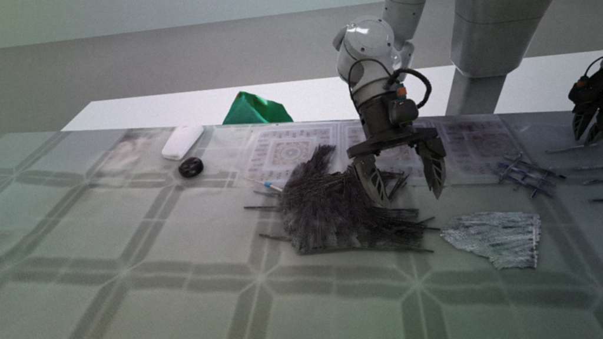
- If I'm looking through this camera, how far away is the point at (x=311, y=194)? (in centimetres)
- 63.4 centimeters.
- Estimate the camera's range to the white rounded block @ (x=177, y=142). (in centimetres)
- Looks like 86.1 centimeters.
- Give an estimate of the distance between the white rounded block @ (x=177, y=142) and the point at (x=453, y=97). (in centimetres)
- 81.1 centimeters
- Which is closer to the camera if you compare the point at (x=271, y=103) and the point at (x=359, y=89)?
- Should be the point at (x=359, y=89).
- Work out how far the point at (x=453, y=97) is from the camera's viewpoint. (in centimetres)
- 90.1 centimeters.
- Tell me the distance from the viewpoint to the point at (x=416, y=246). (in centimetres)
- The depth is 54.6 centimeters.
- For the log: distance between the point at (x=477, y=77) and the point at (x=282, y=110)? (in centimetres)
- It's about 69.6 centimeters.
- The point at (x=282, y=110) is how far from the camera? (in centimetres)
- About 123.7 centimeters.
